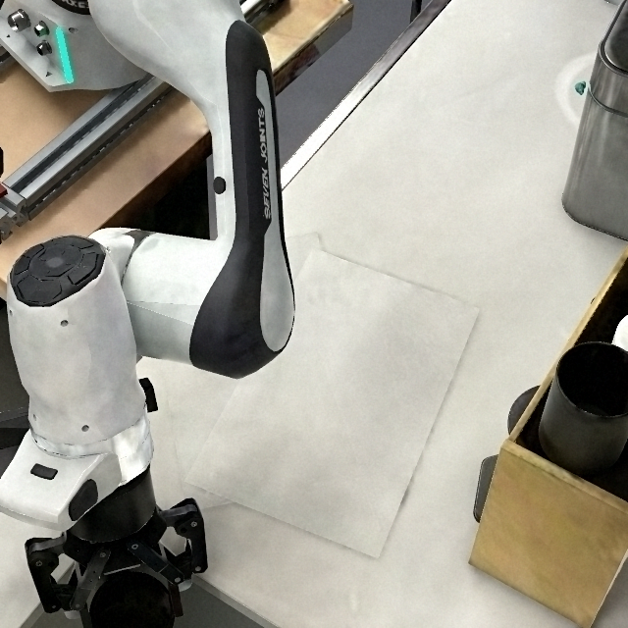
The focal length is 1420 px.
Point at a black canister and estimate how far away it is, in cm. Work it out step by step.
Location: (598, 435)
Opposite edges: (583, 343), (583, 473)
Size in the image = 473 - 343 = 130 px
True size: about 10.0 cm
Depth = focal length * true size / size in the image = 1420 * 10.0 / 130 = 109.2 cm
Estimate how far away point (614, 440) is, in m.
1.016
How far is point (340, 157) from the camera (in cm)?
149.0
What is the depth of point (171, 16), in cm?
102.1
